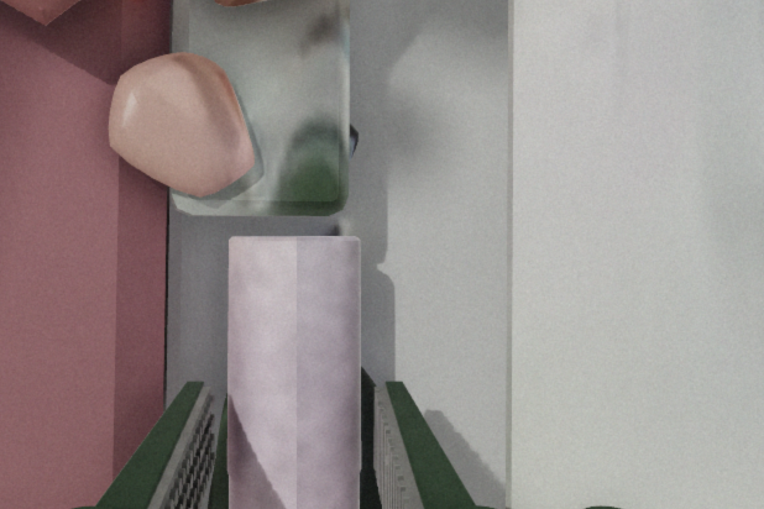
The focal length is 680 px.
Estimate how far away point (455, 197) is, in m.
0.243
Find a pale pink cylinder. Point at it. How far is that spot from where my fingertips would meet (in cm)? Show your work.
Where the fingertips would meet: at (294, 426), depth ~ 18.0 cm
Pale pink cylinder: at (320, 298), depth ~ 18.0 cm
Ahead = object depth - fingertip depth = 18.0 - 18.0 = 0.0 cm
Right of the fingertips ~ 0.7 cm
Down from the fingertips ~ -3.4 cm
Straight-line distance = sqrt(ahead**2 + right**2 + down**2) = sqrt(0.0**2 + 0.7**2 + (-3.4)**2) = 3.5 cm
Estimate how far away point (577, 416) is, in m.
0.149
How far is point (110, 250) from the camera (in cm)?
17.2
